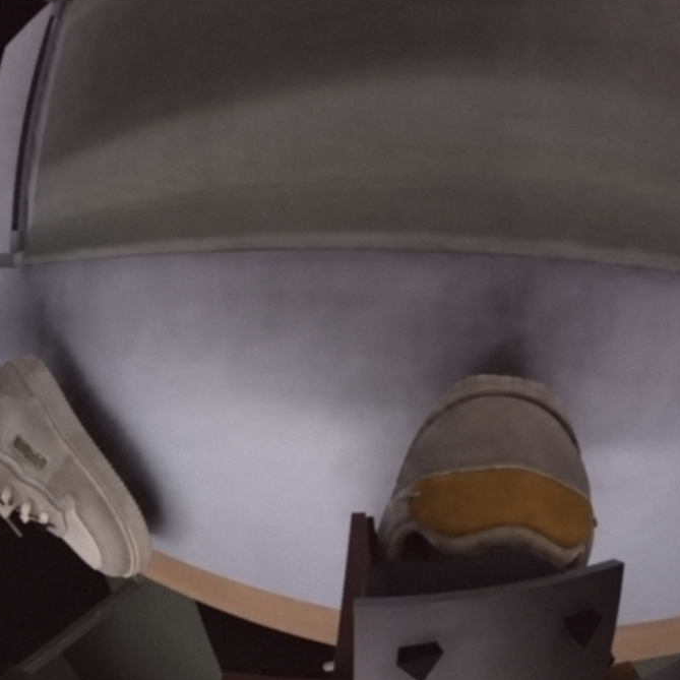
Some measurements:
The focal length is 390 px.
**Question:** What's the depth of point (78, 332) in this frame? Use cm.
**Answer:** 22.9

**Question:** Out of point (13, 356) and point (152, 167), which one is the farther away?
**Answer:** point (13, 356)

**Question:** Tell me the distance from the camera to the cream sneaker located at (26, 408). Use cm.
**Answer:** 17.8

**Question:** Tell me if point (565, 0) is farther away than point (352, 2).
**Answer:** No.

**Question:** Which is closer: point (250, 188), point (133, 616)?
**Answer:** point (250, 188)

**Question:** How distant is the cream sneaker located at (26, 408) from point (13, 356)? Use cm.
**Answer:** 15.0

**Question:** If you measured straight from point (565, 0) to point (250, 188) with a ruler, what would you get? Use cm.
**Answer:** 17.1

**Question:** Please estimate how far point (152, 167) lies from point (78, 332). Use cm.
**Answer:** 12.6

